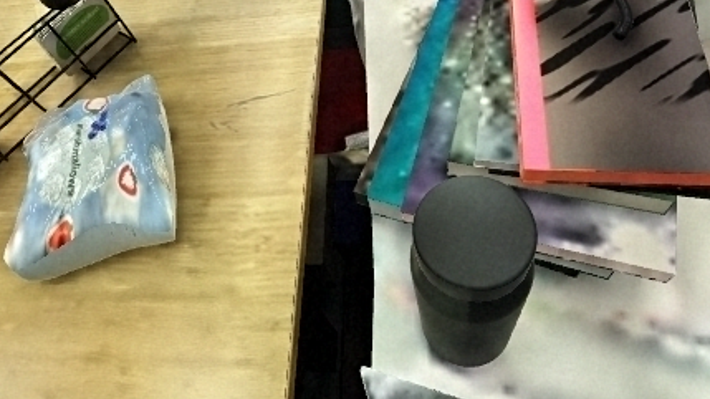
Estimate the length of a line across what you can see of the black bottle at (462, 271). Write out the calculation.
Physical span ~ 7.4 cm
Endpoints: (410, 271), (534, 271)
Span in the image = 534 - 410 = 124 px
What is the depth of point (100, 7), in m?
0.633
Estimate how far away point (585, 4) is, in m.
0.467
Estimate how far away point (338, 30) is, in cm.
166.5
